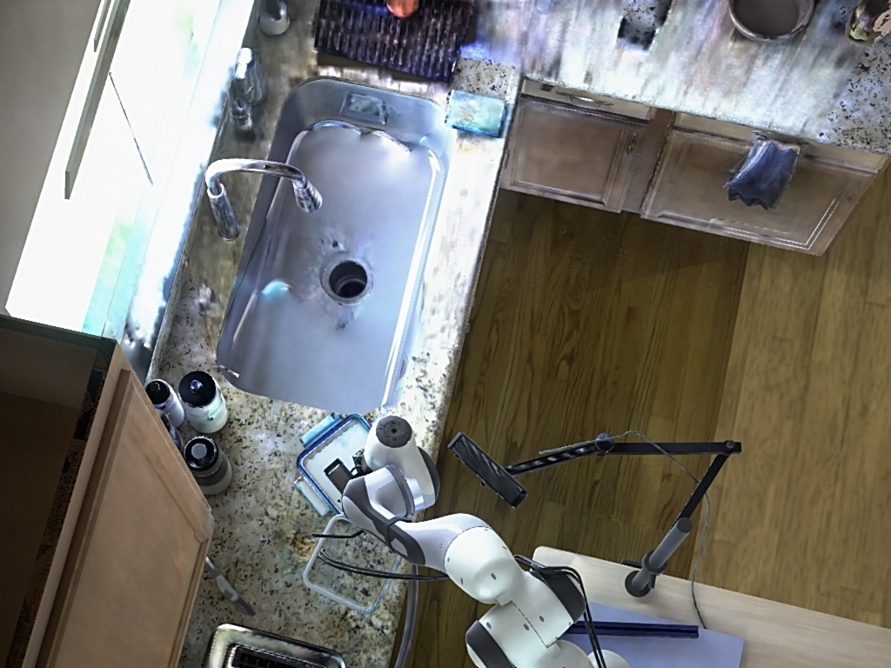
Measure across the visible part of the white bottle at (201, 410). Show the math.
Actual size ≈ 8.3 cm
Endpoints: (187, 417), (225, 400)
Size in the image = √((225 - 187)² + (417 - 400)²) = 42 px
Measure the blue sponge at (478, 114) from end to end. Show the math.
Actual size ≈ 12.6 cm
Endpoints: (448, 107), (504, 120)
Size in the image = √((504 - 448)² + (120 - 107)²) = 57 px
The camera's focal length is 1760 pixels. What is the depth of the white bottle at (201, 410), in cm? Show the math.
Depth = focal length · actual size / size in the image = 1760 · 8.3 / 42 = 347.8 cm
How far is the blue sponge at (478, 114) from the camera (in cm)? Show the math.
Depth = focal length · actual size / size in the image = 1760 · 12.6 / 57 = 389.1 cm
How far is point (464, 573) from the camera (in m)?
2.956
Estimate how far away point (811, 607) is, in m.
4.475
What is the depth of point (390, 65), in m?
3.889
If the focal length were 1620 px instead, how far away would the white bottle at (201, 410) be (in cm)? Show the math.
Depth = focal length · actual size / size in the image = 1620 · 8.3 / 42 = 320.1 cm
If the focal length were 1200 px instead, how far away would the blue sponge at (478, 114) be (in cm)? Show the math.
Depth = focal length · actual size / size in the image = 1200 · 12.6 / 57 = 265.3 cm
